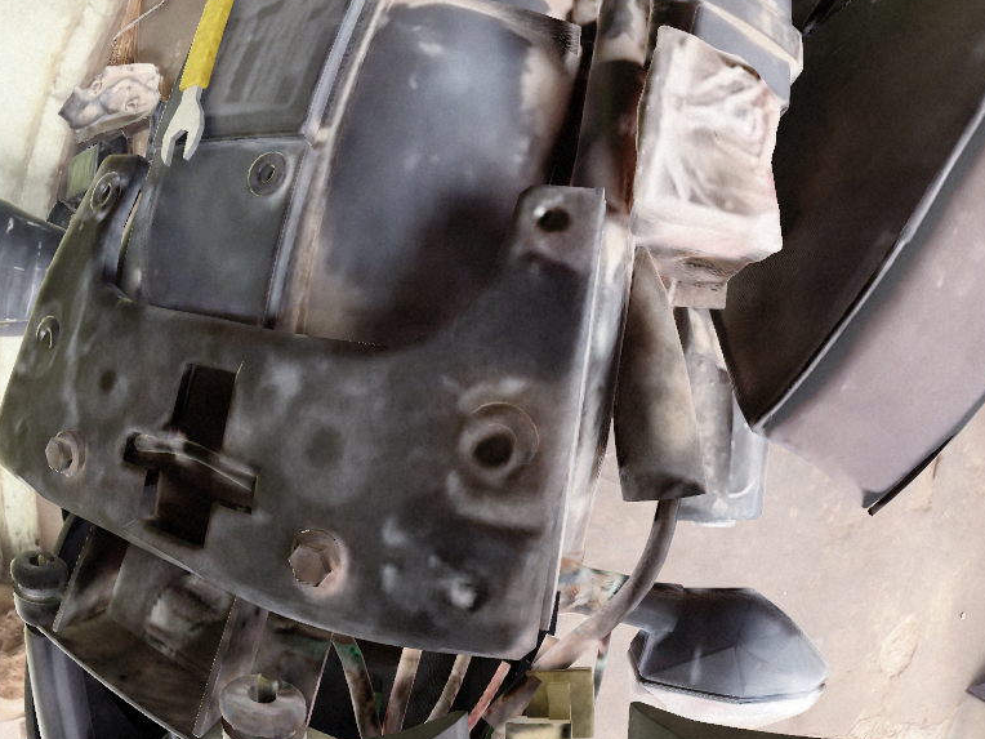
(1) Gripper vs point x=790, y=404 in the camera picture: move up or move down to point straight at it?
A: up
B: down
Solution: A
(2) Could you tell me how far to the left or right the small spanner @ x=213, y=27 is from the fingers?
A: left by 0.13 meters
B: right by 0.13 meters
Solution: A
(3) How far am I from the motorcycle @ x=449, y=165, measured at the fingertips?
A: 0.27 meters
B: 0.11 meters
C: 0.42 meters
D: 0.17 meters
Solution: D
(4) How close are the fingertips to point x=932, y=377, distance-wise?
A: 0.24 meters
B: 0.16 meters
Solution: A
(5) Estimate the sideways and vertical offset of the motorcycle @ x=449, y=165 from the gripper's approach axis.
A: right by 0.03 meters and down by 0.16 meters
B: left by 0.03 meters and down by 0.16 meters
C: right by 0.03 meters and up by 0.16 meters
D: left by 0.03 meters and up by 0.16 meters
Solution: D
